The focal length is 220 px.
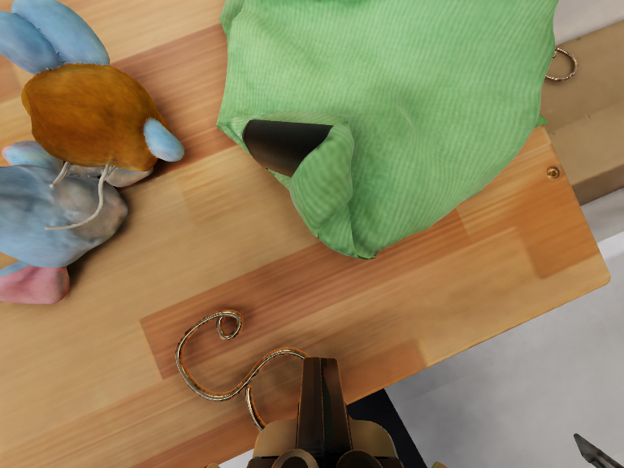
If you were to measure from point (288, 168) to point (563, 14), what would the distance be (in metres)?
0.267

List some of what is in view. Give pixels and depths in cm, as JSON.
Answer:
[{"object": "plush toy", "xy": [70, 80], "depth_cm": 6.9}, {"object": "metal hook", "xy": [261, 425], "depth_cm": 9.1}]

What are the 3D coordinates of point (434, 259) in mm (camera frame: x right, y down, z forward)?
(61, 13, 108)

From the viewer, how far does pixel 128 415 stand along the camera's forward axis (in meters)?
0.101

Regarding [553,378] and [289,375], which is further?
[553,378]

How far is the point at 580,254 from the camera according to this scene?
111 millimetres

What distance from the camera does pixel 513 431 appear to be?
0.680 metres

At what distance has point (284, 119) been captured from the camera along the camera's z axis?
0.078 metres

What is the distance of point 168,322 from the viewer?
103 millimetres

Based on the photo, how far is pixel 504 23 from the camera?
78mm

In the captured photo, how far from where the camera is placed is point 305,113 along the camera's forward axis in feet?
0.234

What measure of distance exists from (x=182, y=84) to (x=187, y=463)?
179 mm

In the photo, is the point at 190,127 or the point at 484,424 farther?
the point at 484,424

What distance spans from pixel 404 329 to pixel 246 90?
0.444 feet

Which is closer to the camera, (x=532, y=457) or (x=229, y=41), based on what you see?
(x=229, y=41)

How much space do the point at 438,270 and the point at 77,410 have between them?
18.1 cm

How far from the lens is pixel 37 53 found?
6.7 cm

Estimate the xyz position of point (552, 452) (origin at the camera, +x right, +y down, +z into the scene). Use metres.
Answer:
(0.750, 0.682, 0.682)
